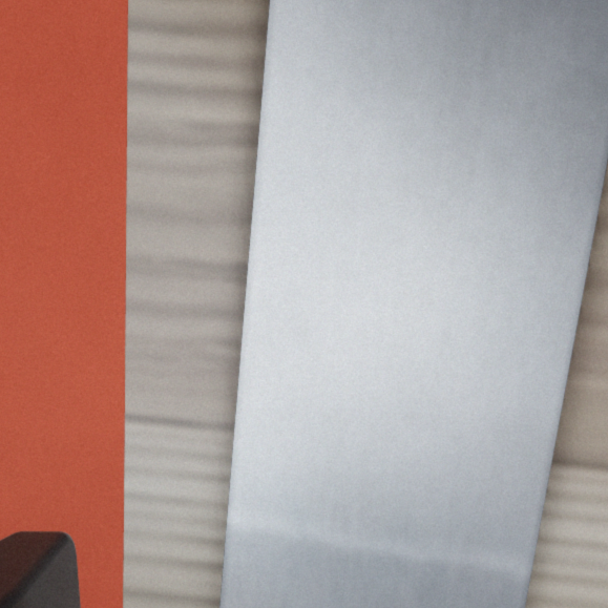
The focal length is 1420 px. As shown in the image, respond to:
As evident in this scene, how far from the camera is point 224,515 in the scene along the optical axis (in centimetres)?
20.4

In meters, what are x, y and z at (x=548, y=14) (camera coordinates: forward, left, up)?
(0.169, -0.029, 0.035)

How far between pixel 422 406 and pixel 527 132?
4.0 cm

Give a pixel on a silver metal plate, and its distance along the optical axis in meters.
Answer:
(416,389), 0.190 meters

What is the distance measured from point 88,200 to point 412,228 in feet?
0.141

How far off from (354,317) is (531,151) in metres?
0.032

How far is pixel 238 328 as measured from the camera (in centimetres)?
19.3

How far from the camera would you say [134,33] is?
0.594ft

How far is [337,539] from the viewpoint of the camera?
201 millimetres

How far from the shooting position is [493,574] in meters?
0.199

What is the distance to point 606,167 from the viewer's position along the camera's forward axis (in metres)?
0.175

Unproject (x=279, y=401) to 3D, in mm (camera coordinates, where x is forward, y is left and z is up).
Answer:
(194, 3, -13)

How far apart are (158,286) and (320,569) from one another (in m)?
0.047

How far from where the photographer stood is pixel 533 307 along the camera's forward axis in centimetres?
18.3

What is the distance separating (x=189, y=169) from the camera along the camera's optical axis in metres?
0.186
